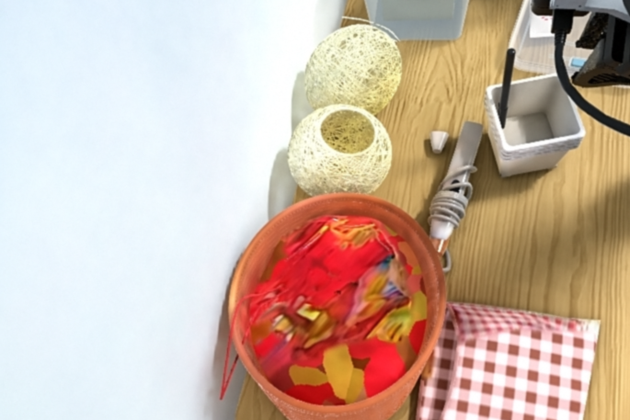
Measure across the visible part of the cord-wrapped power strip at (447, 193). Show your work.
Actual size ≈ 4.5 cm
Edges: (436, 190), (468, 199)
Size in pixels = √((468 - 436)² + (199 - 190)²) = 33 px
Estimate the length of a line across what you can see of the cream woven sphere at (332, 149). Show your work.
Actual size ≈ 12.8 cm
Edges: (287, 151), (391, 148)
Size in pixels = √((391 - 287)² + (151 - 148)²) = 104 px
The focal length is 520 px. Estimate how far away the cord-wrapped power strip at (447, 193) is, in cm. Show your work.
Depth = focal length × actual size / size in pixels = 520 × 4.5 / 33 = 70.9 cm
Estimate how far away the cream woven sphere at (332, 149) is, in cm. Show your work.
Depth = focal length × actual size / size in pixels = 520 × 12.8 / 104 = 64.0 cm
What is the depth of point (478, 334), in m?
0.582
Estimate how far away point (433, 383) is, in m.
0.598
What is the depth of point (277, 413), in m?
0.626
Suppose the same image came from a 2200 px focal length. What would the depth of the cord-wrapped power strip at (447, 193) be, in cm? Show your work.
Depth = focal length × actual size / size in pixels = 2200 × 4.5 / 33 = 300.0 cm
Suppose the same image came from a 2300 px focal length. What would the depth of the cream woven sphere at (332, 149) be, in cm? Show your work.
Depth = focal length × actual size / size in pixels = 2300 × 12.8 / 104 = 283.1 cm
